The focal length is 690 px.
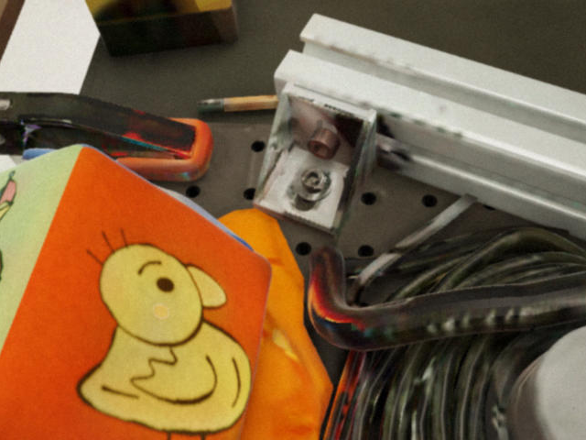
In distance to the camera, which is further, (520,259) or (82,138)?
(82,138)

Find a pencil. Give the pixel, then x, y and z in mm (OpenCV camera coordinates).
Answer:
[219,104], at (-35, -56, 333)

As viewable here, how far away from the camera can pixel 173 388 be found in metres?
0.18

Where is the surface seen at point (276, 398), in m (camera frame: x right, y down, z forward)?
(-0.005, 0.055, 0.212)

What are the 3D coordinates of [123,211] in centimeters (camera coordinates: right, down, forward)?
(-4.4, -0.2, 18.1)

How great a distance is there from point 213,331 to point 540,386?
88mm

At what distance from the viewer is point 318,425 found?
221 millimetres

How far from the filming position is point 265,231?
282mm

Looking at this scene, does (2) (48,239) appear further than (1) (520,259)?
No

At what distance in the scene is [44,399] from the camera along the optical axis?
0.503 feet

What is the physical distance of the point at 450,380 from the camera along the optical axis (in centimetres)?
20.1

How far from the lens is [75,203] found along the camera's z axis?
0.17 m

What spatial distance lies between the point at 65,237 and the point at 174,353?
41 millimetres

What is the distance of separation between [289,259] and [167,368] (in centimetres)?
10.0

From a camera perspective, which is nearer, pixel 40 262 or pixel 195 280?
pixel 40 262

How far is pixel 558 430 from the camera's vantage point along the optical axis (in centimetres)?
16.0

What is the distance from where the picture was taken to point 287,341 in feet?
0.74
